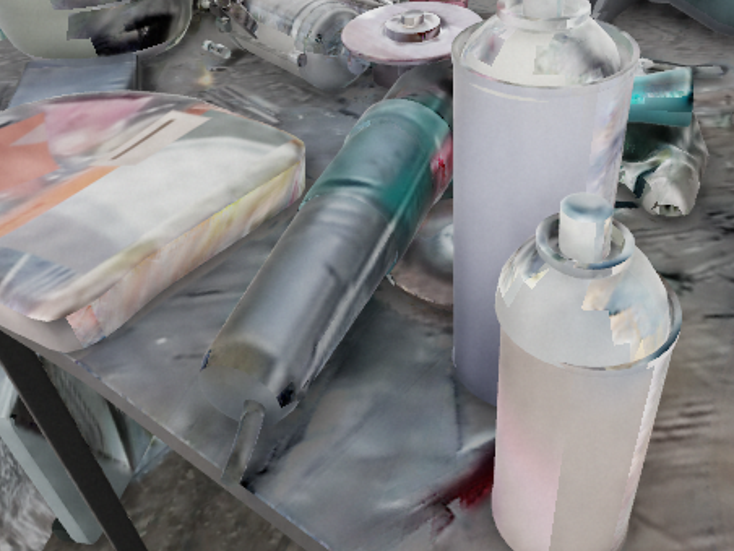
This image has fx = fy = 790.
The camera sees the white spray can near x=585, y=291 at a depth of 218 mm.
The camera sees the angle grinder near x=286, y=303 at a depth of 353 mm.
The nearer to the camera, of point x=179, y=72 and point x=574, y=184, is point x=574, y=184.
Of the starter motor near x=273, y=25 and point x=224, y=200, the one nearer the lens is point x=224, y=200.
